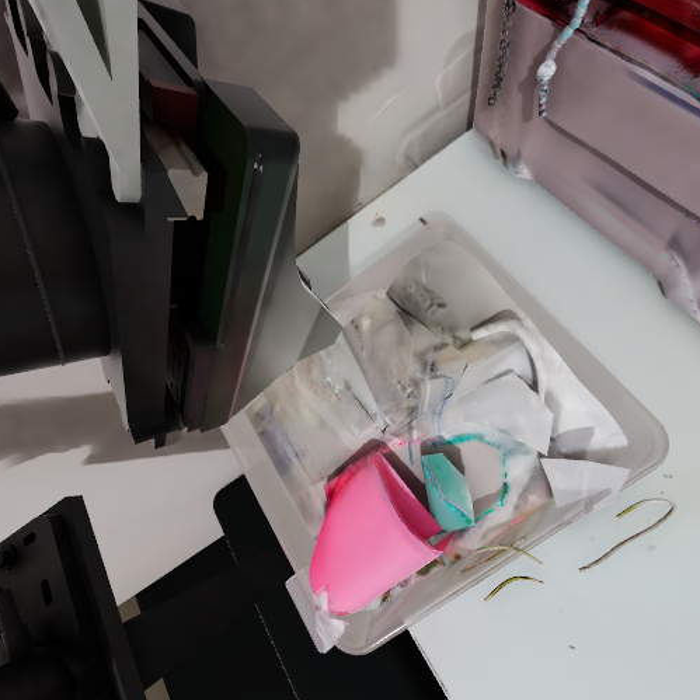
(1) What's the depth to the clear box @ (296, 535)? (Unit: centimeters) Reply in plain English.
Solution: About 17.0 cm.
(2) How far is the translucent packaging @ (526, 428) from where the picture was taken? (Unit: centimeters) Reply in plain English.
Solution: Estimated at 16.6 cm.
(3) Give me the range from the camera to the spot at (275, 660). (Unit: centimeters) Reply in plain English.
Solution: Looks like 95.5 cm.
